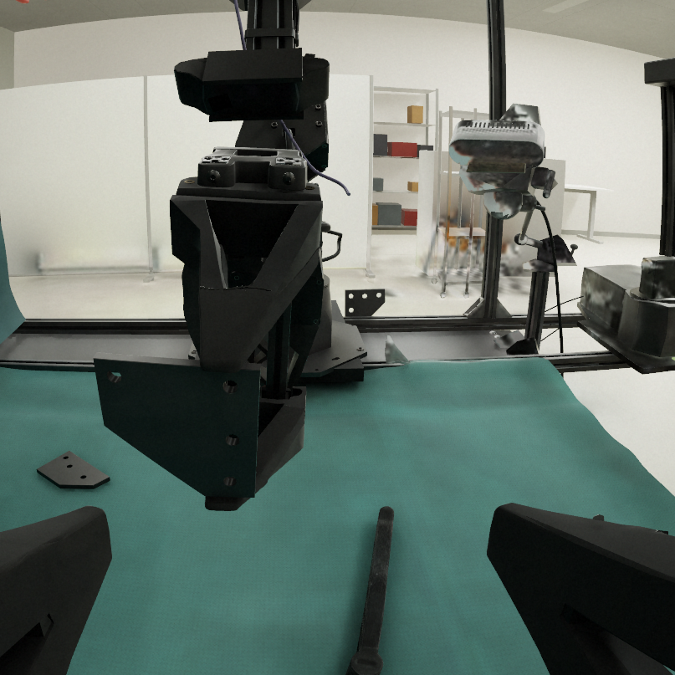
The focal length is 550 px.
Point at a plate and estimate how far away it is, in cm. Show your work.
Location: (145, 405)
Edges: (103, 420), (257, 431)
Size in pixels = √((257 - 103)² + (431 - 420)²) = 154 px
True size ≈ 5.3 cm
Distance = focal length · true size / size in pixels = 550 · 5.3 / 154 = 18.9 cm
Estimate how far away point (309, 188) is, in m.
0.220
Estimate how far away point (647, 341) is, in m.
0.582
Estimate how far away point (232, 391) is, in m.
0.171
